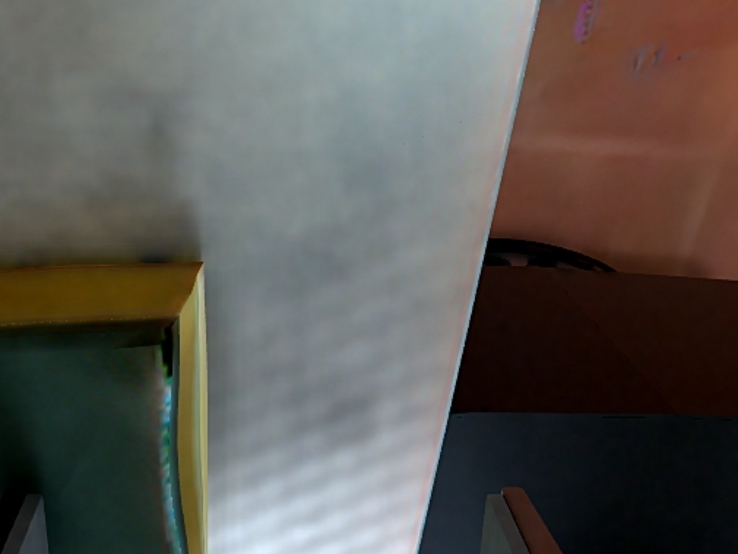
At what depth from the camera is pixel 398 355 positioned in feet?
0.749

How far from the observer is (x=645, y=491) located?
743 mm

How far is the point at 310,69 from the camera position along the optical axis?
0.644 ft

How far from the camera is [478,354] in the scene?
76.9 centimetres

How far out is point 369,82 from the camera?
0.200 metres

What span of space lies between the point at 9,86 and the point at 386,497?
0.139 m

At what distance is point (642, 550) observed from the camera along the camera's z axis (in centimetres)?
76.9

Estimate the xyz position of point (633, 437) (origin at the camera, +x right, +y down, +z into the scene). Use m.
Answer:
(0.197, 0.123, 0.719)

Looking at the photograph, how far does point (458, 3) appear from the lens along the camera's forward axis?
0.197 metres

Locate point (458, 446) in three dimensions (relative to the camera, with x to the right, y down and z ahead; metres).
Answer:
(0.065, 0.127, 0.691)

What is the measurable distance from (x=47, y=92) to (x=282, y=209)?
0.056 meters

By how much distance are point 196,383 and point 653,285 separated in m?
0.828

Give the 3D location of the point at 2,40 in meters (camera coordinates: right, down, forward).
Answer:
(-0.073, -0.047, 0.181)

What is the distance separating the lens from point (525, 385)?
2.395ft

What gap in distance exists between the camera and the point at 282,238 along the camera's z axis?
0.689ft
